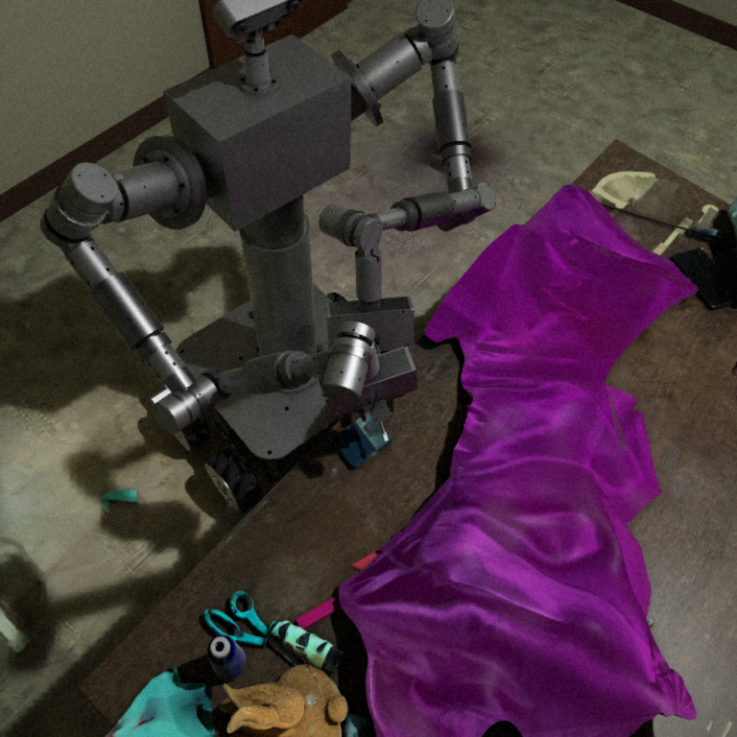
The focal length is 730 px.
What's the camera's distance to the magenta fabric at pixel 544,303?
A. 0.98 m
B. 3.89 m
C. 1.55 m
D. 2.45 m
C. 1.55 m

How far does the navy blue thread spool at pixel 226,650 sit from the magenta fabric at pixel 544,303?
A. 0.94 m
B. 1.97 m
A. 0.94 m

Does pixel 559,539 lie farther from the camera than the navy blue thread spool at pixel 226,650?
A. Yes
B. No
A. Yes

